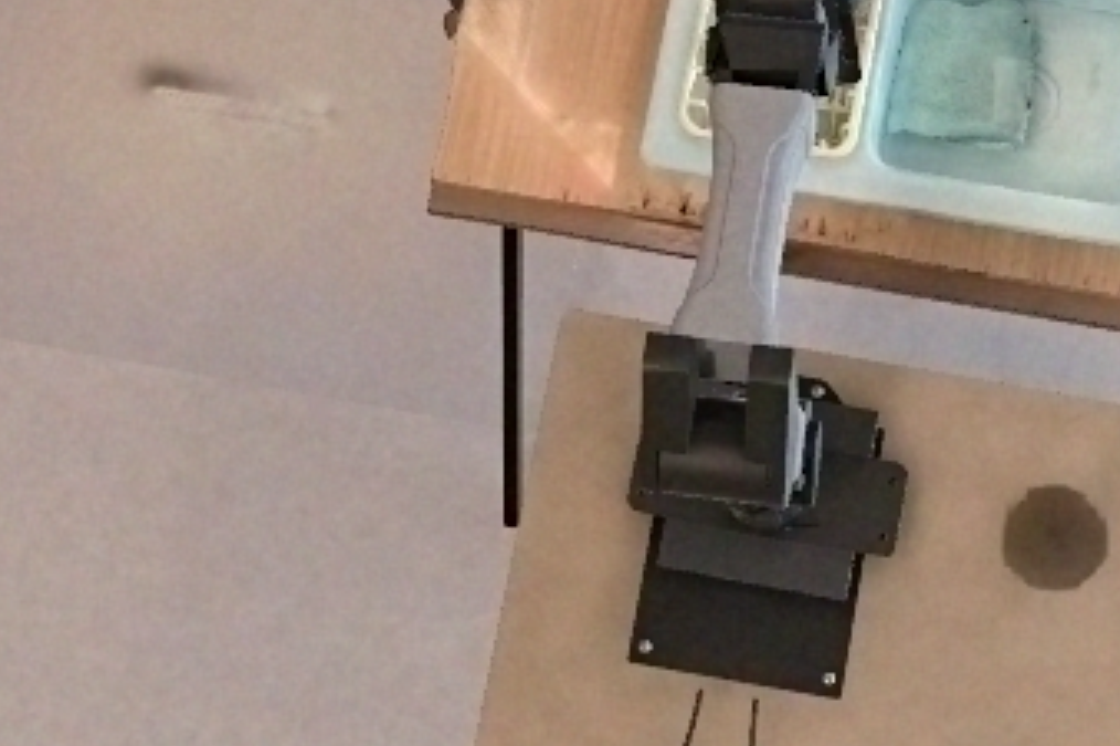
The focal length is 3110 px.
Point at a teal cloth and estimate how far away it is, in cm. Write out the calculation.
Position in the image: (952, 64)
Edges: (953, 142), (977, 6)
Span in pixels = √((977 - 953)² + (142 - 6)²) = 138 px
True span ≈ 10.4 cm
Depth = focal length × true span / span in pixels = 3110 × 10.4 / 138 = 234.4 cm
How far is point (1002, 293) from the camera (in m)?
2.305
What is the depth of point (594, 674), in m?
2.286
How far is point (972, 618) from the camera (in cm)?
226.4
